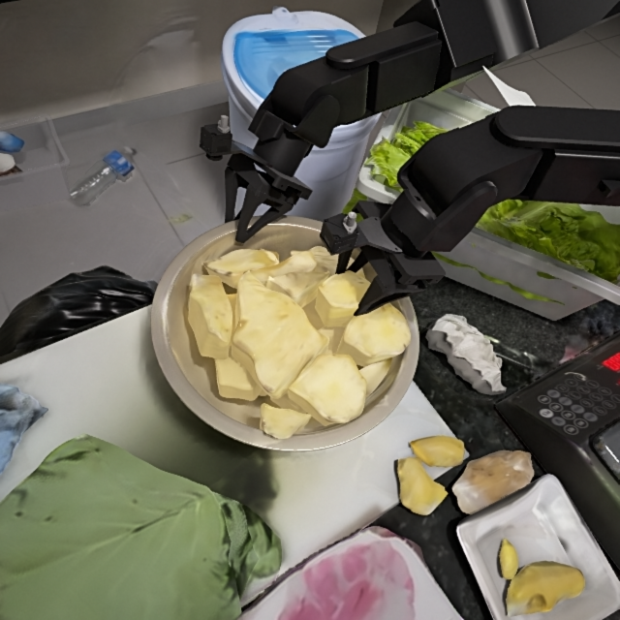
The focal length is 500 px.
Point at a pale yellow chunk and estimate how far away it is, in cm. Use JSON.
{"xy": [328, 304], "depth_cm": 53.7}
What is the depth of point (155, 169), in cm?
210.4
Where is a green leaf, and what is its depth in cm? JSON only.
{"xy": [241, 545], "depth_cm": 51.6}
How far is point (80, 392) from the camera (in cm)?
59.8
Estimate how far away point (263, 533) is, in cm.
53.7
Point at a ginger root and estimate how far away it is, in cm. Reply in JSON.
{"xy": [476, 486], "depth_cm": 58.4}
